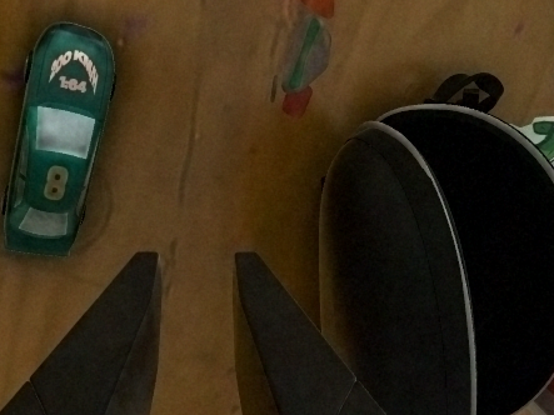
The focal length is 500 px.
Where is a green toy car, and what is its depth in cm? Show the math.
Location: (58, 146)
Edge pixels: (39, 254), (78, 25)
Size in the image = sqrt((78 - 39)^2 + (254 - 25)^2) = 232 px
True size: about 7.0 cm
Distance from the camera = focal length * true size / size in the image = 500 * 7.0 / 232 = 15.1 cm
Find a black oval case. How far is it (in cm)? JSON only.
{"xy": [452, 316], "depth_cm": 14.5}
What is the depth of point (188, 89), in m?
0.168
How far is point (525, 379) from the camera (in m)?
0.217
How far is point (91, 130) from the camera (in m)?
0.148
